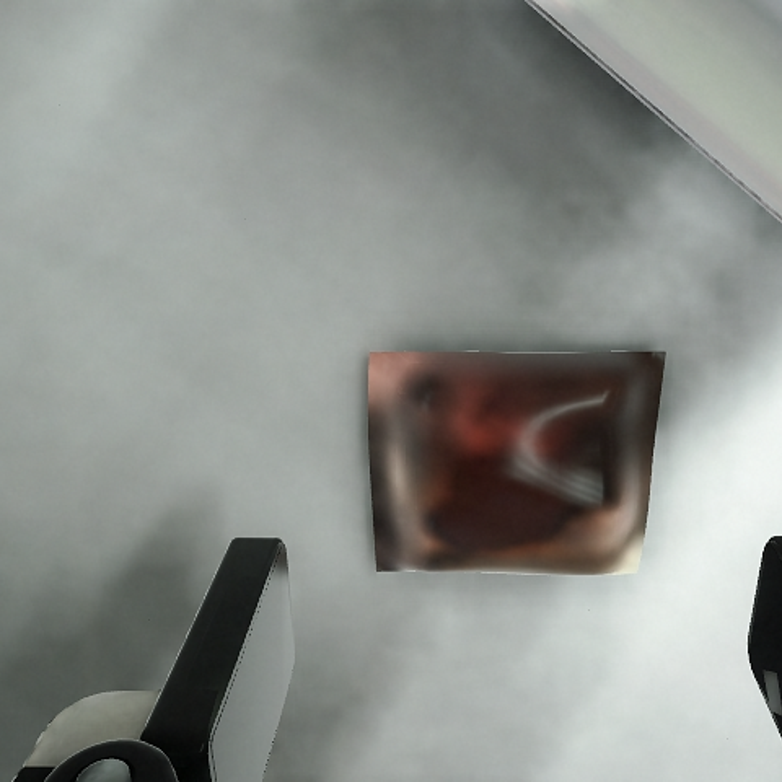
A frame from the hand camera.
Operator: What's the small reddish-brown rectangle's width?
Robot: around 2.2 in
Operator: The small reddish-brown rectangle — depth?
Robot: around 6.3 in
